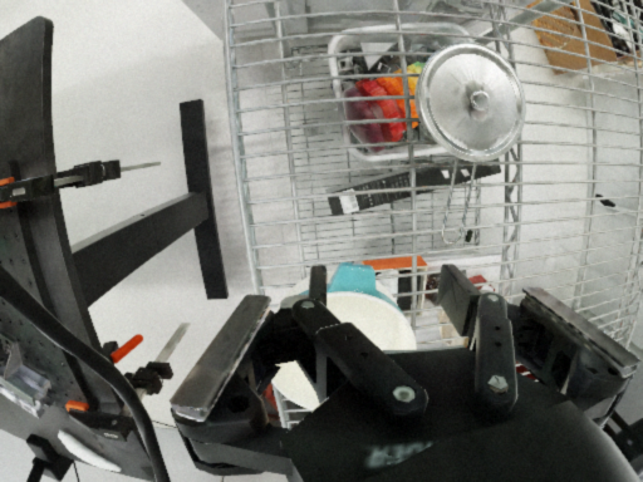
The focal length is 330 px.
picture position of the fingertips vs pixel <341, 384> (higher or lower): Higher.
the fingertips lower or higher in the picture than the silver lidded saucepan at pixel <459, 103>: Lower.
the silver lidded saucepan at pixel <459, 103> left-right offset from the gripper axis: Right 7.4 cm.
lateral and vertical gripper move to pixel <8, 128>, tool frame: Left 35.4 cm, then up 11.4 cm.
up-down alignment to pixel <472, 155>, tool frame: Up 6.2 cm.
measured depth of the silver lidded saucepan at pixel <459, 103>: 22.3 cm.
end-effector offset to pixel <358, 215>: Left 0.1 cm, then up 0.3 cm, then forward 11.7 cm.
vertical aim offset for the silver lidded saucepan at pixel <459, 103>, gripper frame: Up 10.2 cm.
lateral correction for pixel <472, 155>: Right.
